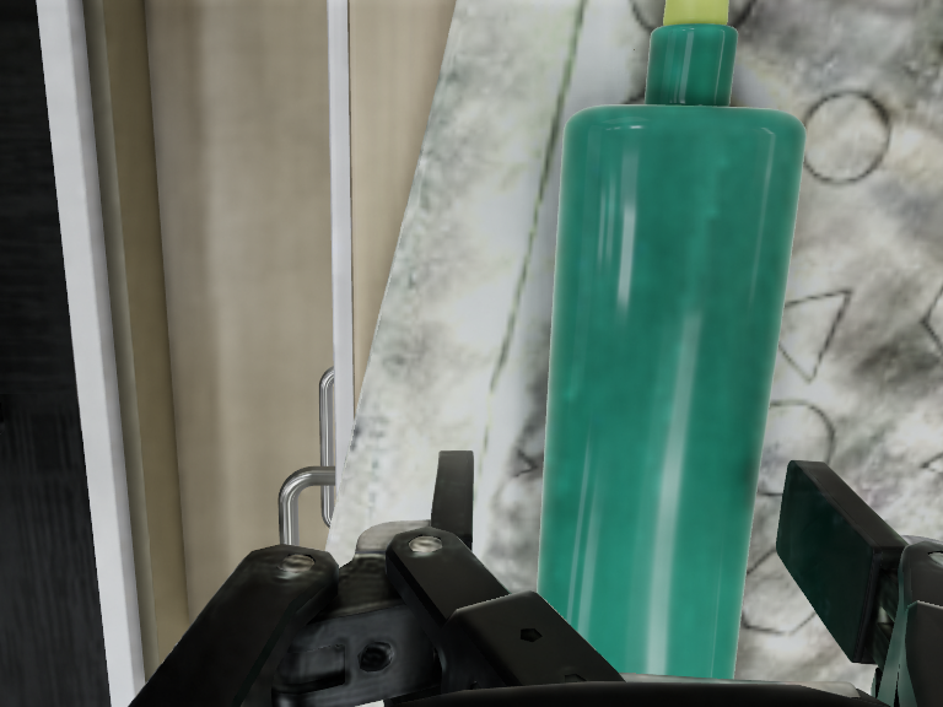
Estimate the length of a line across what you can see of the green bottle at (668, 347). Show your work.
True size: about 4.5 cm
Endpoints: (551, 334), (775, 360)
Apparent size = sqrt((775 - 551)^2 + (360 - 334)^2) = 226 px
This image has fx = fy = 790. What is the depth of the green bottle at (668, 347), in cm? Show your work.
Distance from the camera = focal length * true size / apparent size = 790 * 4.5 / 226 = 15.7 cm
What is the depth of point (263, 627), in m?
0.10
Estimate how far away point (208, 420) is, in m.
0.64
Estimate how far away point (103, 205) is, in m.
0.51
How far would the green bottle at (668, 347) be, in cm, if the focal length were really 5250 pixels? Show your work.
Distance from the camera = focal length * true size / apparent size = 5250 * 4.5 / 226 = 104.5 cm
